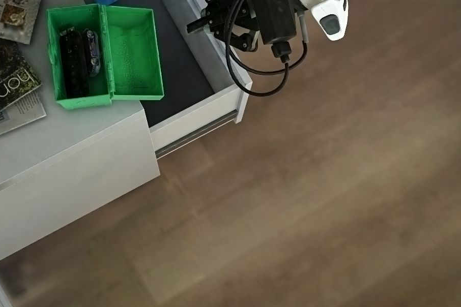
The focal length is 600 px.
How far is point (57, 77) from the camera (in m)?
0.849
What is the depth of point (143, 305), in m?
1.439
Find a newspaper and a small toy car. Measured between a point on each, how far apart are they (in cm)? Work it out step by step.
Newspaper: pixel (22, 108), depth ≈ 88.1 cm
Small toy car: pixel (91, 37), depth ≈ 87.3 cm
Offset across the image ≈ 14.6 cm
Depth offset = 88.1 - 87.3 = 0.8 cm
Straight-line distance = sqrt(offset across the image^2 + depth offset^2) = sqrt(14.6^2 + 0.8^2) = 14.6 cm
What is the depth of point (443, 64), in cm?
155.6
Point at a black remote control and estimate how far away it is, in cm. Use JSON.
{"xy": [71, 71], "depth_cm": 87.7}
